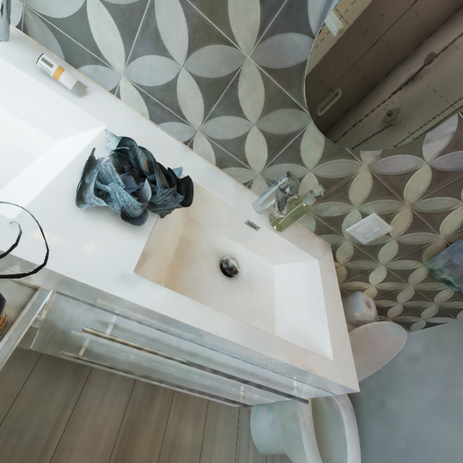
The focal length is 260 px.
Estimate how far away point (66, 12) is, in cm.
56.9
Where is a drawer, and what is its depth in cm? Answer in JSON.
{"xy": [178, 354], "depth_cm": 61.5}
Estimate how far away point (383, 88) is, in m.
0.591
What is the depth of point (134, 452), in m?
1.026
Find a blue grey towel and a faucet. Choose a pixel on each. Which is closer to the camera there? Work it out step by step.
Blue grey towel: pixel (155, 187), depth ≈ 52.5 cm
Faucet: pixel (258, 204), depth ≈ 80.2 cm
Comparison: 52.5 < 80.2
Closer: blue grey towel
